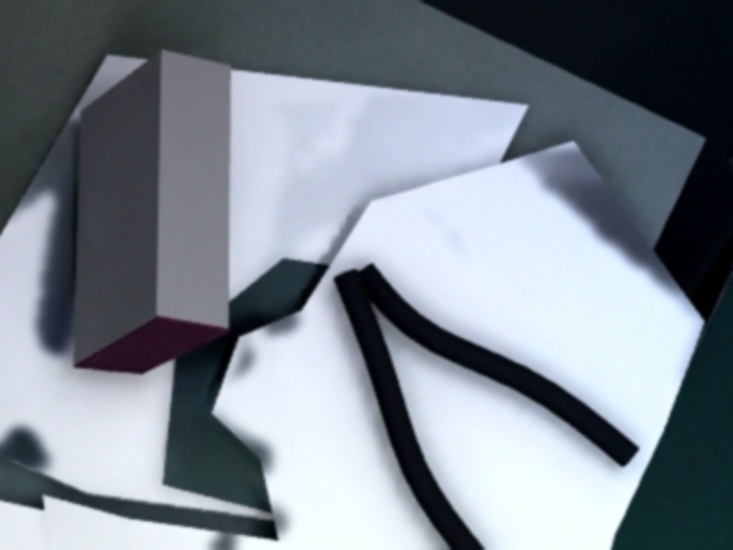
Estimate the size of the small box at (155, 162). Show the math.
Real size ~ 14.7 cm
Edges: (150, 370), (159, 51)
Size in the image = sqrt((159 - 150)**2 + (370 - 51)**2) = 319 px
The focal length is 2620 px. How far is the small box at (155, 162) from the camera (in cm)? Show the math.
Distance = focal length * real size / size in the image = 2620 * 14.7 / 319 = 120.7 cm
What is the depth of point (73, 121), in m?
1.273
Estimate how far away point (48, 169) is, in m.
1.264
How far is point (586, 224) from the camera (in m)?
1.251
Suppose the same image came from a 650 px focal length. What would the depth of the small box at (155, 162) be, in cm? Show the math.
Distance = focal length * real size / size in the image = 650 * 14.7 / 319 = 30.0 cm
